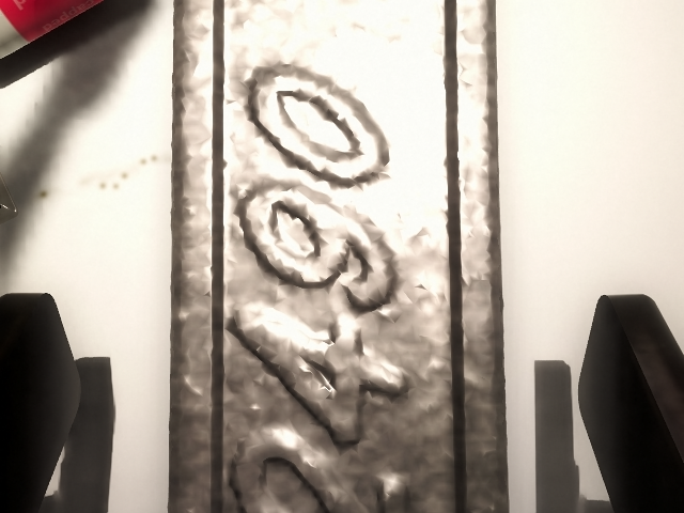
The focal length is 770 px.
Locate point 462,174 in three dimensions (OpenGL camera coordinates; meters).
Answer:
(0.018, 0.012, -0.115)

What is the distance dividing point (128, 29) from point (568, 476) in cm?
11.8

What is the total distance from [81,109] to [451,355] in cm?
8.5

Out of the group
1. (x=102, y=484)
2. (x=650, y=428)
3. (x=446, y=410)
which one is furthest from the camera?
(x=102, y=484)

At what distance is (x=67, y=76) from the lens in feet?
0.481

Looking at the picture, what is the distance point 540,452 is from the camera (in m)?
0.140

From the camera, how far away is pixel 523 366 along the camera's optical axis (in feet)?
0.464

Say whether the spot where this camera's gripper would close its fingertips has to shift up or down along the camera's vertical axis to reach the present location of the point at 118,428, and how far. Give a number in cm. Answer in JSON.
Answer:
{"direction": "down", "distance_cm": 2.6}

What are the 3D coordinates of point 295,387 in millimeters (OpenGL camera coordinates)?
(-7, -19, -113)

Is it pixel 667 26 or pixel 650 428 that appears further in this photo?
pixel 667 26

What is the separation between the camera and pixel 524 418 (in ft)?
0.461

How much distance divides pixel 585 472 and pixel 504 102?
7.0 cm

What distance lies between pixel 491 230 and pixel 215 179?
0.138ft

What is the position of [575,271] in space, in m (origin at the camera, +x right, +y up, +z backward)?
(0.044, -0.003, -0.143)

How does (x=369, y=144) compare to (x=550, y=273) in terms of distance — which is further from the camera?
(x=550, y=273)

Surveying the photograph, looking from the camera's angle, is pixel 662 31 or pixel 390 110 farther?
pixel 662 31

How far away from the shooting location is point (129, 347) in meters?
0.142

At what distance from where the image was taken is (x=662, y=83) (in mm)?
147

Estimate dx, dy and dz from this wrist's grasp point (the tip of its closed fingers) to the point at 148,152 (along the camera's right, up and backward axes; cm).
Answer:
(-3.4, 2.6, -2.5)

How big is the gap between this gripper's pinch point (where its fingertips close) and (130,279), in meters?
0.043

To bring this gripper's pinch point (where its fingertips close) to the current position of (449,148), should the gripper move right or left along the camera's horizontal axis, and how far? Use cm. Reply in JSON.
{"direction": "right", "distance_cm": 1.9}

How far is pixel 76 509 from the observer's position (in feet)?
0.456

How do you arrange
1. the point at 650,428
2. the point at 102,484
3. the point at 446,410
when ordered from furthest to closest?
1. the point at 102,484
2. the point at 446,410
3. the point at 650,428

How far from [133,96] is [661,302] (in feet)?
0.350

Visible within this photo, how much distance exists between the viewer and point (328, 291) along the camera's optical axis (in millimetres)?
115

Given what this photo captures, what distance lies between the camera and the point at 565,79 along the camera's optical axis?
5.78 inches

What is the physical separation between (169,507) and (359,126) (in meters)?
0.063
